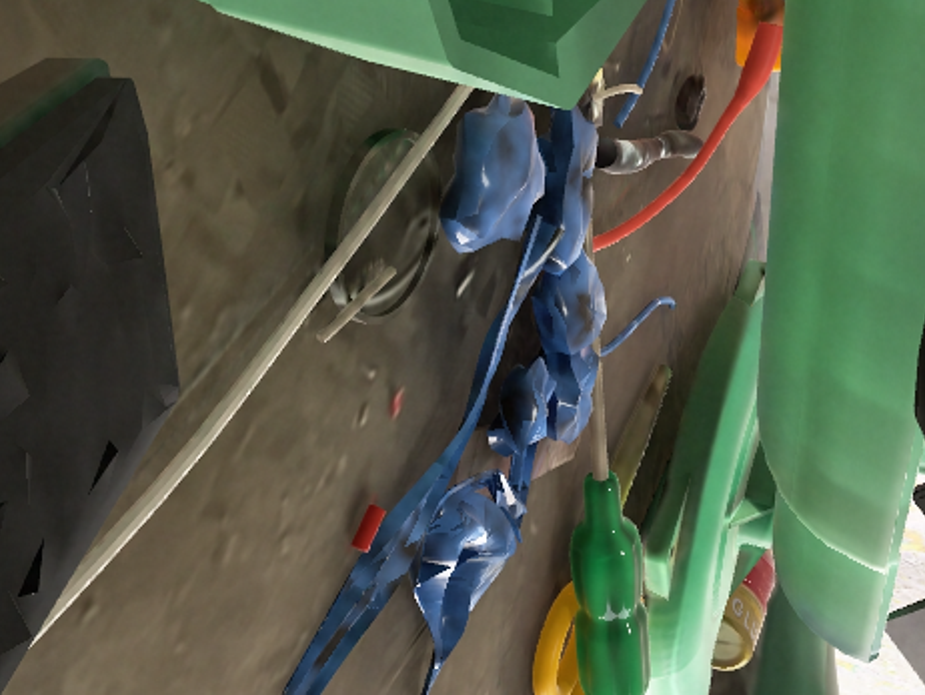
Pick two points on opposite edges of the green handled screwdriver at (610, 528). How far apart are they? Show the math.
Real span ≈ 1.8 cm
Edges: (572, 532), (636, 527)
Span in pixels = √((636 − 572)² + (532 − 527)²) = 64 px
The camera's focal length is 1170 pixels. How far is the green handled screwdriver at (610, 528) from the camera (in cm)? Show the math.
Depth = focal length × real span / span in pixels = 1170 × 1.8 / 64 = 32.9 cm
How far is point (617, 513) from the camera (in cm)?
32.9
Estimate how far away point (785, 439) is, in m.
0.136
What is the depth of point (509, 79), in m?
0.105
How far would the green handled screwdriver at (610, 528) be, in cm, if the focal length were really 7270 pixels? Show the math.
Depth = focal length × real span / span in pixels = 7270 × 1.8 / 64 = 204.5 cm
